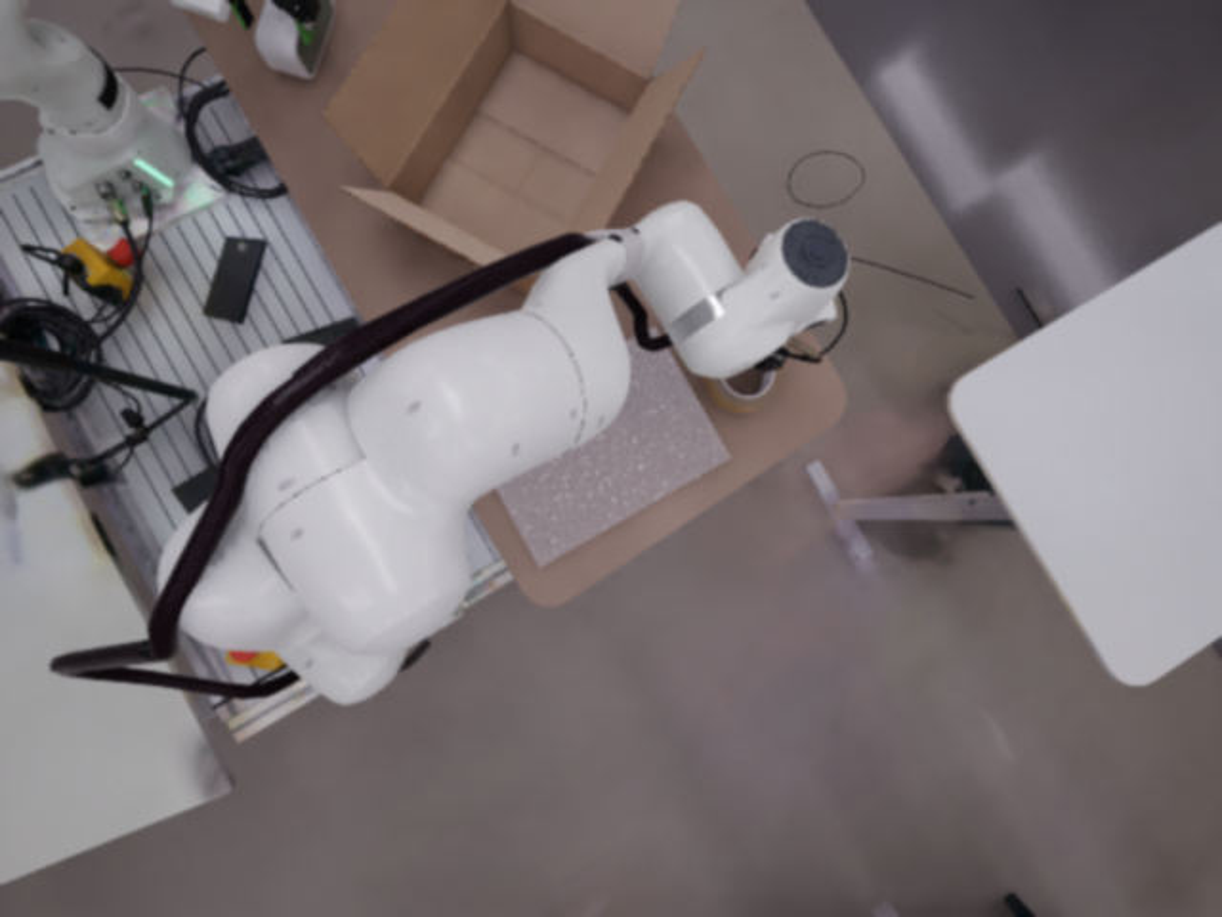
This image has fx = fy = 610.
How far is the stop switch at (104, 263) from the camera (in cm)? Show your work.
True size ≈ 10.4 cm
Edge pixels: (80, 288), (127, 240)
Apparent size = √((127 − 80)² + (288 − 240)²) = 67 px
Distance = focal length × true size / apparent size = 610 × 10.4 / 67 = 94.7 cm
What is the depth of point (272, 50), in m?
0.902
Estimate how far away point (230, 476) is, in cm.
36.4
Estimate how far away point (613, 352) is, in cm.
43.8
